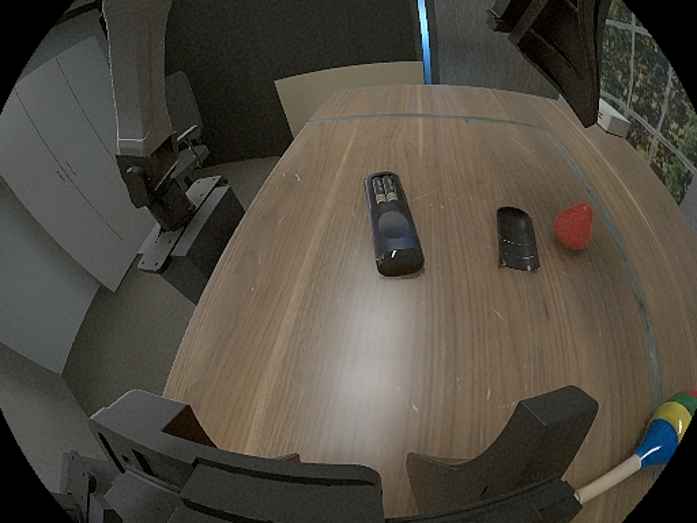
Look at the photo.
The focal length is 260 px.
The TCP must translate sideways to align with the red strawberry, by eight inches right.
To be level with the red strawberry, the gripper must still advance three inches.
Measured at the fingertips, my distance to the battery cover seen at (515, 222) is ten inches.
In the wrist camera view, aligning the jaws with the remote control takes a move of one inch right and five inches up.
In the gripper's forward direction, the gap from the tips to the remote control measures five inches.
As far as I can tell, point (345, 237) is ten inches from the camera.
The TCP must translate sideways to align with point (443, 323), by three inches right.
